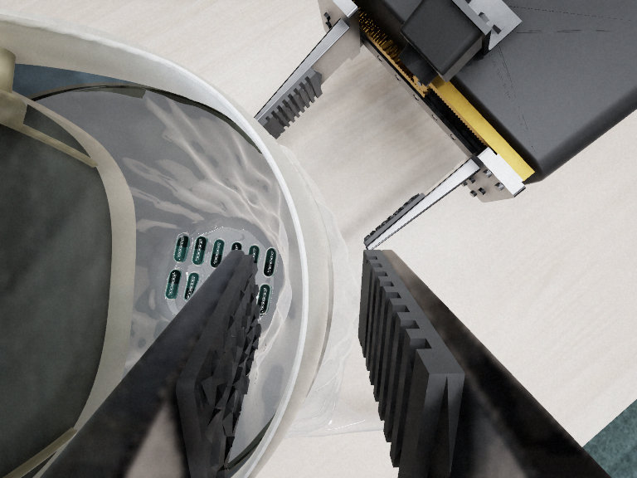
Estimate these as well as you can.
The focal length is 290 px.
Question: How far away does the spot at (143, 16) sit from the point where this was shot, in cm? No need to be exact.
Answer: The camera is 24 centimetres from the spot at (143, 16).

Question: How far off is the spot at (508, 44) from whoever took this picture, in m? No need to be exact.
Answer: 0.12 metres, roughly.

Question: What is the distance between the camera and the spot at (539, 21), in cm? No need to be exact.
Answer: The spot at (539, 21) sits about 12 centimetres away.

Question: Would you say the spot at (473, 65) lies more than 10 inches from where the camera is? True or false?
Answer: false

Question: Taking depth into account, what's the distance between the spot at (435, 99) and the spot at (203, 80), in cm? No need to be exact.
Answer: 13 centimetres or so.

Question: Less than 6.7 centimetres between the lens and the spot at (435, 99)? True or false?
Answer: false

